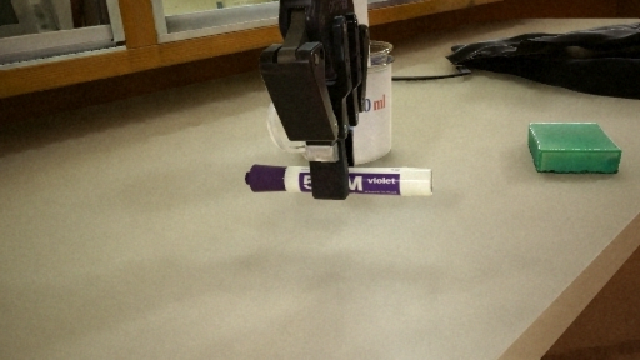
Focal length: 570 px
[request] Work out whether the green sponge at pixel (545,150) or the black cloth at pixel (566,73) is the more distant one.
[reply] It's the black cloth.
[request] Is pixel (229,283) located more distant from the camera compared to pixel (250,163)? Write 1 for yes and 0 for no.
[reply] 0
[request] Which is closer to where the photo was taken from, pixel (605,238) or pixel (120,153)?
[reply] Pretty sure it's pixel (605,238).
